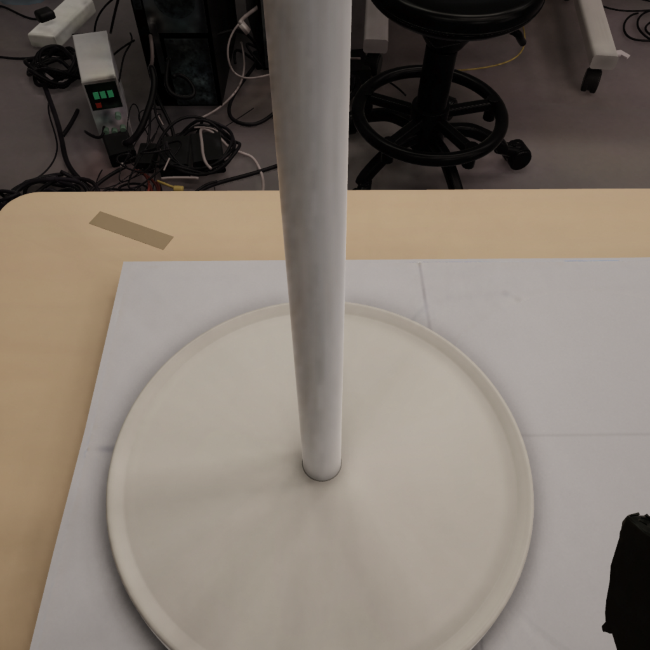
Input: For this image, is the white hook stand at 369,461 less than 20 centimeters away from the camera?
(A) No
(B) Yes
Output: (A)
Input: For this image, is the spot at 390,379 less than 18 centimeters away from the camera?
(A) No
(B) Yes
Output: (A)
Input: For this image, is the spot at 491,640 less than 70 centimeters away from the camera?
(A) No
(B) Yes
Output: (B)
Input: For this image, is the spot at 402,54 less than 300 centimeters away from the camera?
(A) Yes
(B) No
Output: (A)
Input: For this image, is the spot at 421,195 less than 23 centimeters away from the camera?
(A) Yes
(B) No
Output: (B)
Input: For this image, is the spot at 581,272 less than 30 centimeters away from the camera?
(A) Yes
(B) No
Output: (B)
